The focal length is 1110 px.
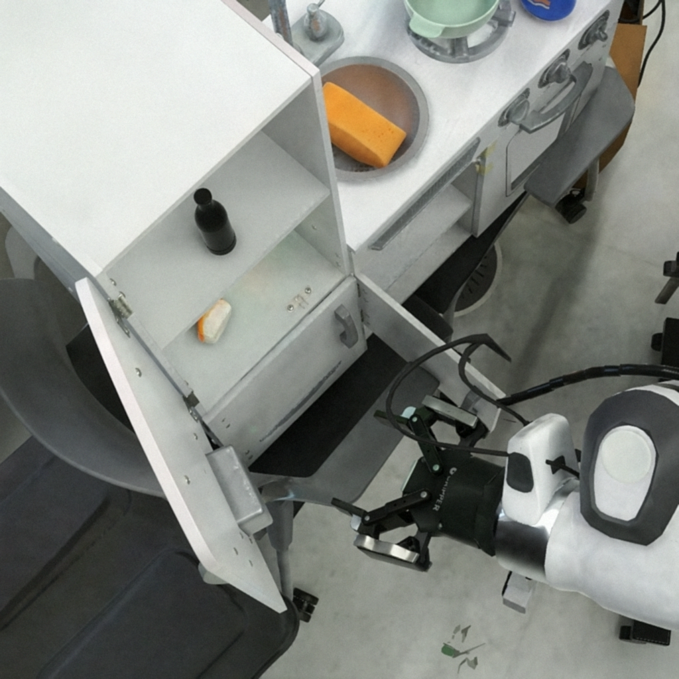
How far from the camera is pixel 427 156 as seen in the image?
1.322 meters

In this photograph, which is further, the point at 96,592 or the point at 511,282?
the point at 511,282

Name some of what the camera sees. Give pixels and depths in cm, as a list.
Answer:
- black bottle (223, 239): 109.5 cm
- tap knob (315, 18): 132.9 cm
- oven knob (520, 107): 137.9 cm
- white panel (221, 481): 117.0 cm

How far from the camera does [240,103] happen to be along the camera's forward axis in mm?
930

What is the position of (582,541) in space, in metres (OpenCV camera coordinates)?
(0.184, 0.153, 0.842)

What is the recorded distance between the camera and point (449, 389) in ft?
4.833

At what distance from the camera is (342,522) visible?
81.45 inches

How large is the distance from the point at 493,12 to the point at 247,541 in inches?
26.28

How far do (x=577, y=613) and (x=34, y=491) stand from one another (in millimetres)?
972

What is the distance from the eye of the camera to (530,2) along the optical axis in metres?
1.340

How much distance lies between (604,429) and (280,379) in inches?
26.55

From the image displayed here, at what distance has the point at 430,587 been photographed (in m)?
2.020

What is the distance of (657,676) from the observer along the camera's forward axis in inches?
76.66

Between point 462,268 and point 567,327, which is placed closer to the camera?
point 462,268

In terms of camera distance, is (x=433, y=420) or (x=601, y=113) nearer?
(x=433, y=420)

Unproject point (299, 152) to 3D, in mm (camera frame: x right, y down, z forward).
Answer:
(-41, -189, 1129)

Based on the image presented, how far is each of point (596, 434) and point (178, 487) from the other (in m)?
0.307

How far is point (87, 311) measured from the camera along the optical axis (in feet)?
2.776
